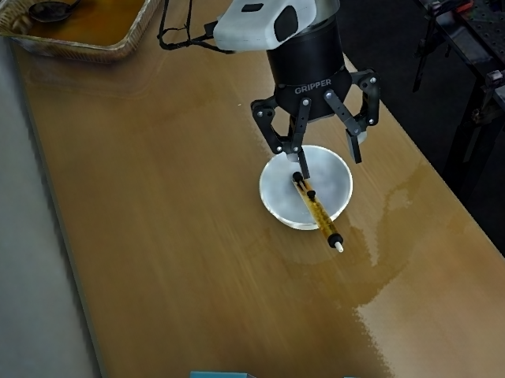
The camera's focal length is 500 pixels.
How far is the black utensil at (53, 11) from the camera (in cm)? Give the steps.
Real span ≈ 8.4 cm
Edge pixels: (28, 13), (73, 10)
Apparent span = √((73 − 28)² + (13 − 10)²) = 45 px
Depth = focal length × real span / apparent span = 500 × 8.4 / 45 = 93.3 cm
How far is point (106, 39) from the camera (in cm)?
95.4
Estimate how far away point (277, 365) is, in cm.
63.6
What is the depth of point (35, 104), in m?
0.893
